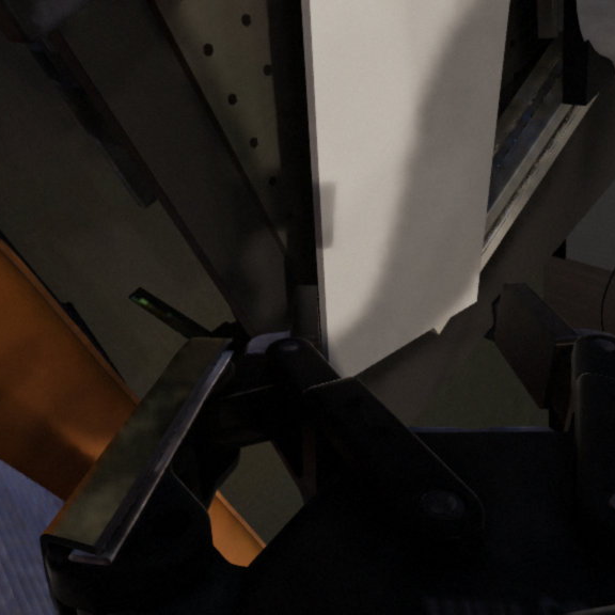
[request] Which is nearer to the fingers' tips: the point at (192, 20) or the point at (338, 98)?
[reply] the point at (338, 98)
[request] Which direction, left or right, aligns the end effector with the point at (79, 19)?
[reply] left
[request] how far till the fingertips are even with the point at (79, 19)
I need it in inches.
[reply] about 3.4 inches
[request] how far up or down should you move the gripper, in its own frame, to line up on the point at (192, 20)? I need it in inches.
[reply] up: 3.3 inches
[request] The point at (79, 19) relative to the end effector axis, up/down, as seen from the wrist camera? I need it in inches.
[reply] up: 3.3 inches
